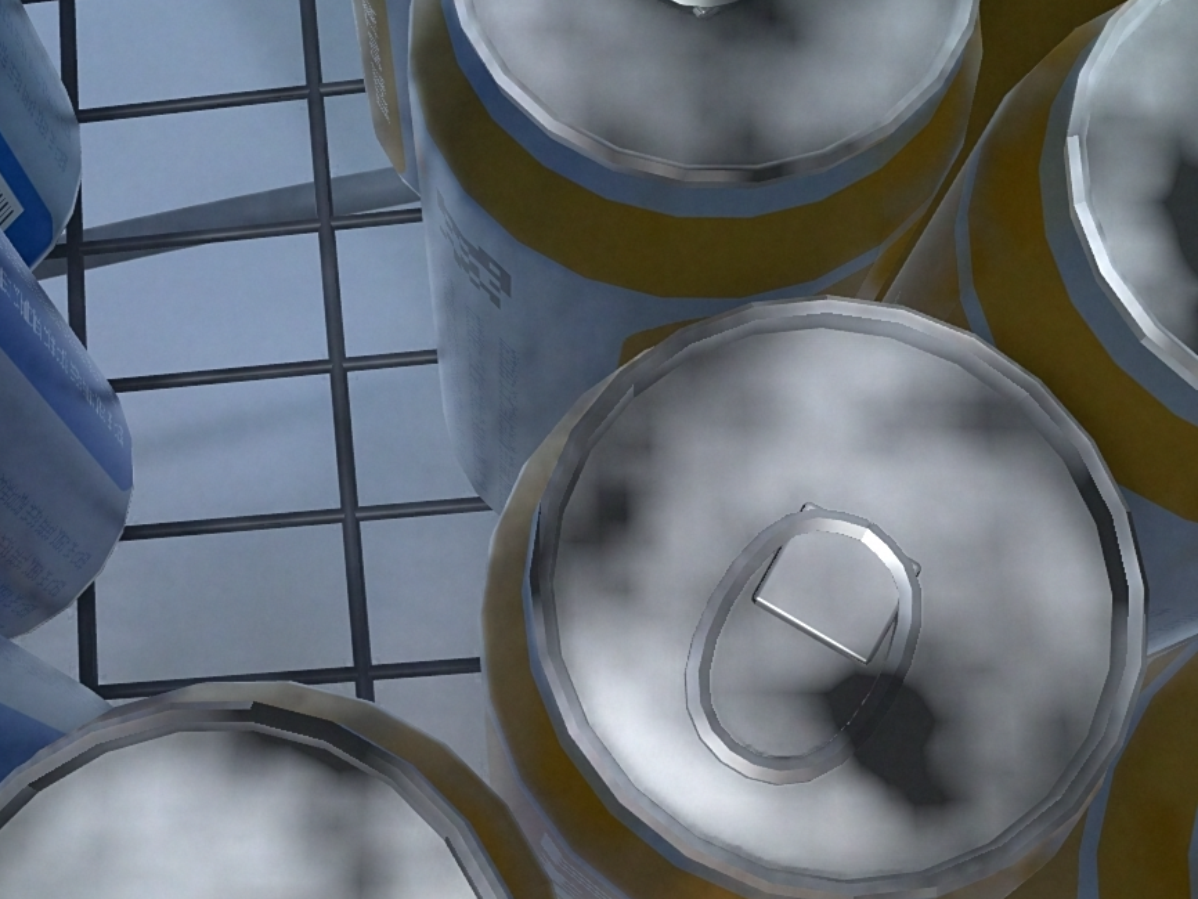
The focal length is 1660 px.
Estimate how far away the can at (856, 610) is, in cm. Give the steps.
Actual span ≈ 6.1 cm
Opposite edges: (478, 610), (1147, 610)
Span in pixels = 1147 - 478 = 669 px
Depth = focal length · actual span / span in pixels = 1660 · 6.1 / 669 = 15.1 cm
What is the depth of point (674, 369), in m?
0.158
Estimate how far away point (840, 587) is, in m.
0.149
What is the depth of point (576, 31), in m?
0.169
